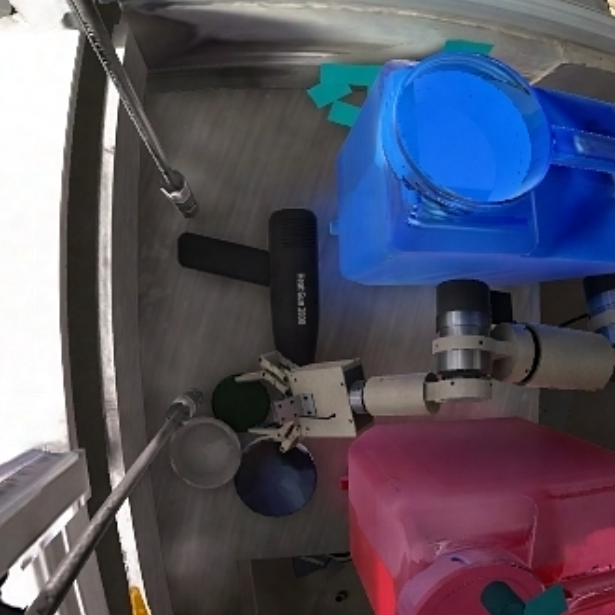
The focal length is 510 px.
The estimated depth of the teal flat strip at (x=548, y=602) from the camera is 306 millimeters.
From the lens, the blue jerrycan at (x=597, y=172) is about 367 millimeters away.
The depth at the pink jerrycan at (x=576, y=489) is 389 millimeters.
As the crow flies, the blue jerrycan at (x=597, y=172) to the pink jerrycan at (x=576, y=489) is 281 millimeters.
Along the camera's viewing axis, pixel (x=539, y=220) is 377 millimeters out.
